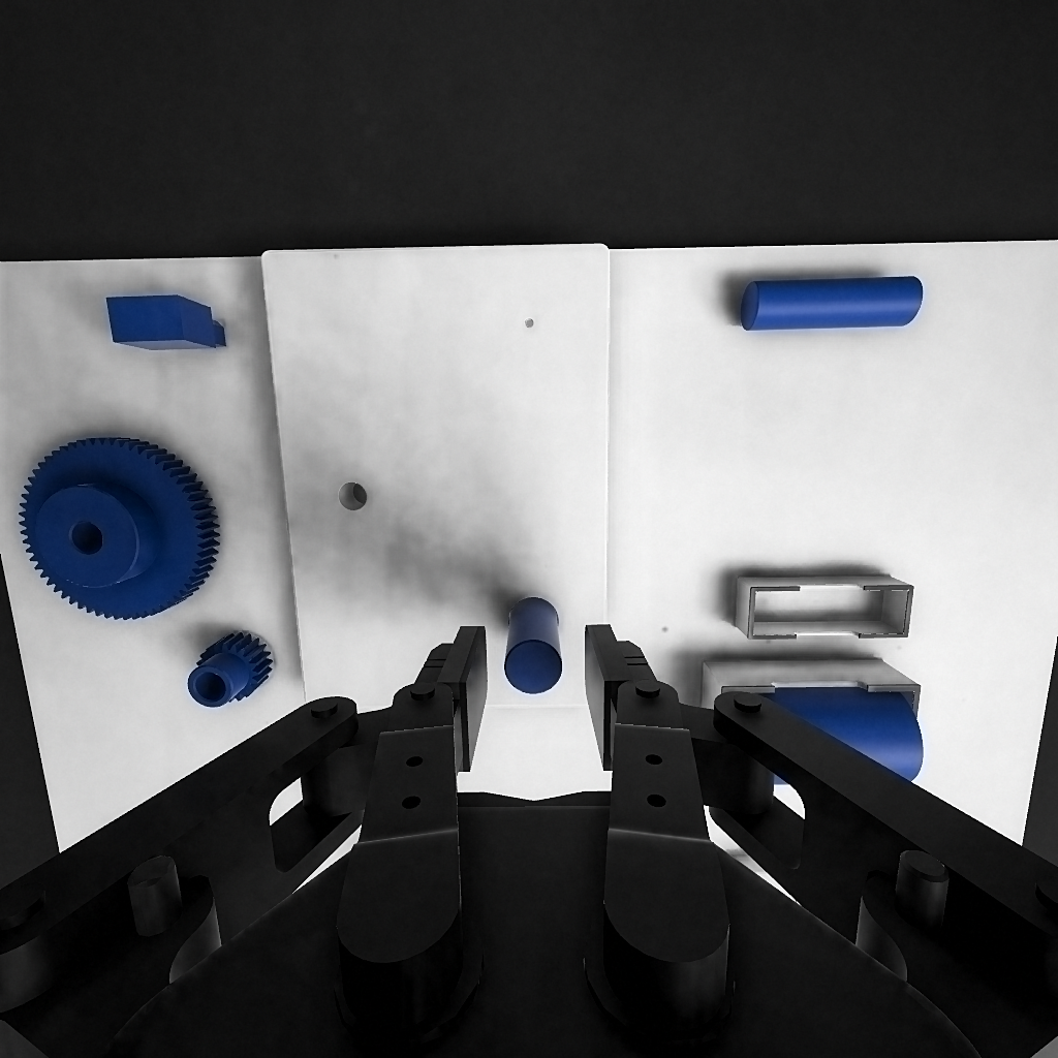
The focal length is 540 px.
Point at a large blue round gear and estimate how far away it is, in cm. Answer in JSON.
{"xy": [78, 514], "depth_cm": 17.0}
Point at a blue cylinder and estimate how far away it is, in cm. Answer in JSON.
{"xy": [531, 663], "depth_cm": 14.7}
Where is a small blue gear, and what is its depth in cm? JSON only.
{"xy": [226, 668], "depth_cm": 18.0}
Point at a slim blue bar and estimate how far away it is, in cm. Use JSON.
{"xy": [864, 305], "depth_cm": 16.2}
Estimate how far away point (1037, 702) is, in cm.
20.0
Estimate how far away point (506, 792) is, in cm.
20.9
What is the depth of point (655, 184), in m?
0.18
